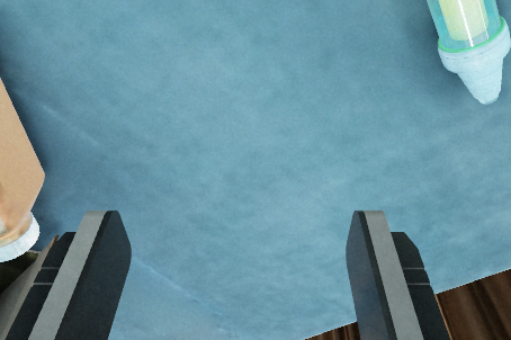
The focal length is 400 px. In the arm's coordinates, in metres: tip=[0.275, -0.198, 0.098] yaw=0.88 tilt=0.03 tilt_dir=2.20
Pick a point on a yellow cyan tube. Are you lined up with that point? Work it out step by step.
Yellow cyan tube: at (471, 44)
Going straight down, the gripper lands at: (248, 30)
Offset right in the picture ≈ 0.108 m
Offset up in the picture ≈ 0.005 m (measured in the arm's xy plane; from this camera angle, the point appears below the landing spot)
Picture right, in the arm's axes = (cos(yaw), sin(yaw)) = (cos(0.88), sin(0.88)) = (0.637, 0.771)
Picture up, in the arm's axes = (-sin(yaw), cos(yaw)) = (-0.771, 0.637)
Move = offset right × picture right + offset up × picture up = 0.108 × (0.637, 0.771) + 0.005 × (-0.771, 0.637) = (0.065, 0.086) m
Goal = tip + move = (0.275, -0.198) + (0.065, 0.086) = (0.340, -0.112) m
Length of the move = √(0.065² + 0.086²) = 0.108 m
Lined up (within 0.02 m)? 0.108 ≥ 0.02, so no
